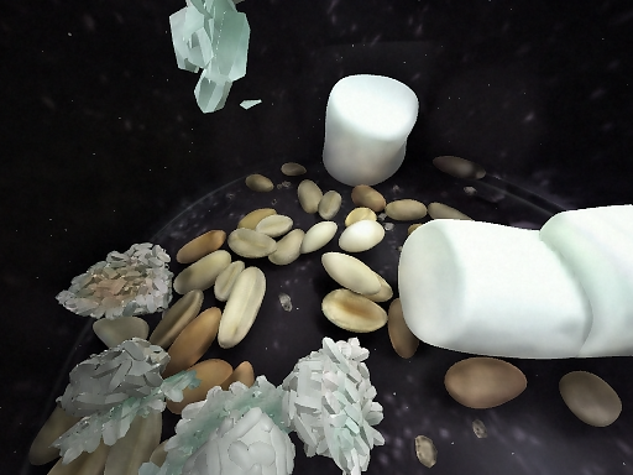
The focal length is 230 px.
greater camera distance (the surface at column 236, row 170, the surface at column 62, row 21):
the surface at column 236, row 170
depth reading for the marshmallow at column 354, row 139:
7.3 cm
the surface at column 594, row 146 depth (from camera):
6.8 cm
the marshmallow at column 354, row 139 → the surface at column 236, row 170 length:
5.1 cm
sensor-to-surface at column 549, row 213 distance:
8.0 cm
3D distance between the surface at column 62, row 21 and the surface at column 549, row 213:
14.2 cm
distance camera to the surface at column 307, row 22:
7.4 cm
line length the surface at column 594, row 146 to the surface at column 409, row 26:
6.6 cm
